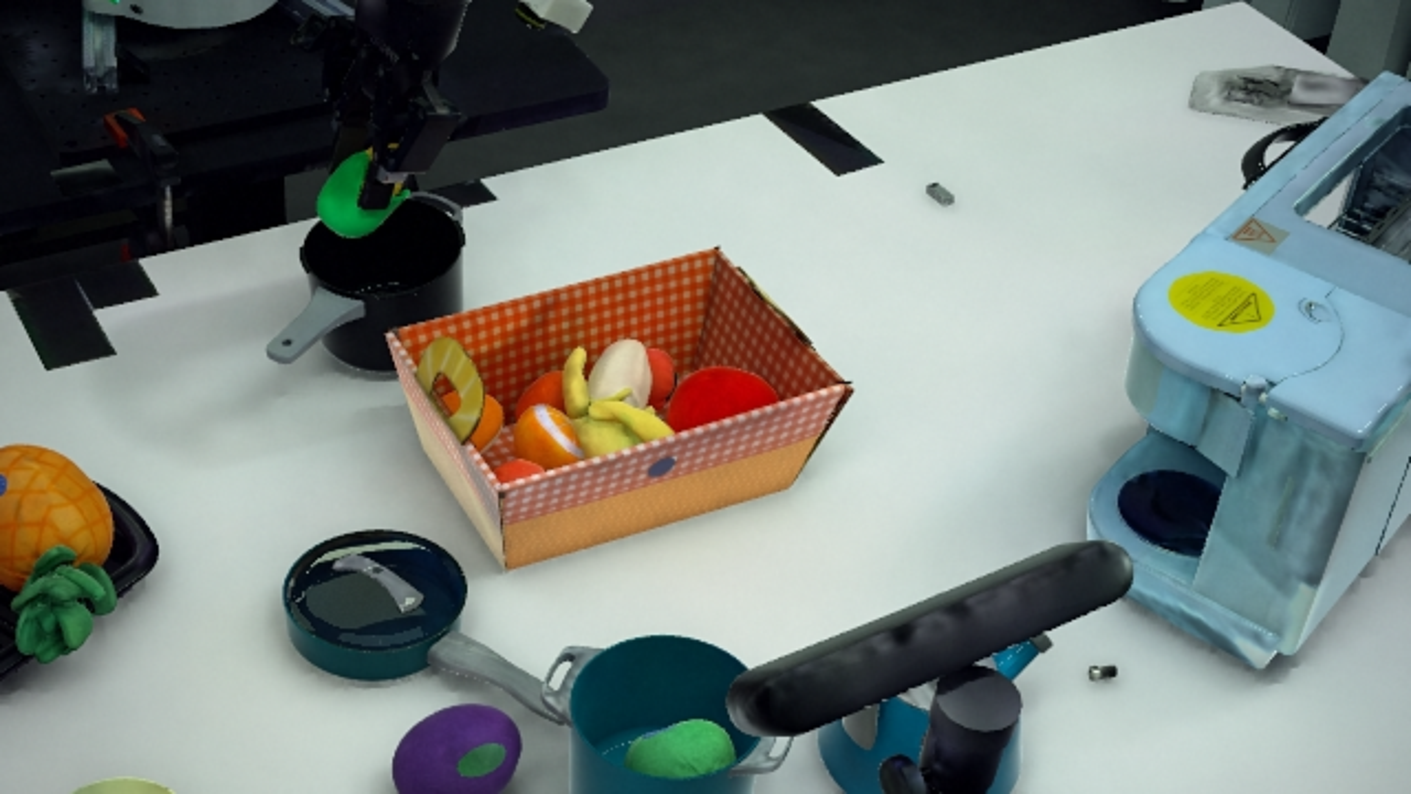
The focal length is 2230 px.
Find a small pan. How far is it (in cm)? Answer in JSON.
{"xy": [439, 653], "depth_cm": 136.5}
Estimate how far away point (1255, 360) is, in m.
1.359
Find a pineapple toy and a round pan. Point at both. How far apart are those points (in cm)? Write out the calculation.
Pineapple toy: pixel (71, 508), depth ≈ 136.1 cm
Round pan: pixel (340, 603), depth ≈ 137.4 cm
Difference in the image plane ≈ 17.3 cm
Depth difference = 137.4 - 136.1 = 1.3 cm
Straight-line distance = sqrt(difference in the image plane^2 + depth difference^2) = sqrt(17.3^2 + 1.3^2) = 17.3 cm
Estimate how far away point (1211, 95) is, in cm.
203.8
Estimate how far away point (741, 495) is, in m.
1.526
